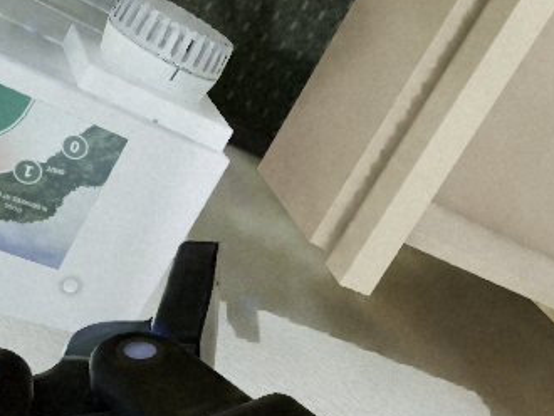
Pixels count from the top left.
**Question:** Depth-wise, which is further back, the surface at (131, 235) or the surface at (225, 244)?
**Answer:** The surface at (225, 244).

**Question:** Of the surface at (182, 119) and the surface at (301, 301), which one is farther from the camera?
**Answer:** The surface at (301, 301).

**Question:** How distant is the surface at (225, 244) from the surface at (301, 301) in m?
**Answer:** 0.075 metres.

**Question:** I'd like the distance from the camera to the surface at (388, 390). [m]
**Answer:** 0.636 metres.

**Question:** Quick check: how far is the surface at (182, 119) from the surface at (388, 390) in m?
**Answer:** 0.294 metres.

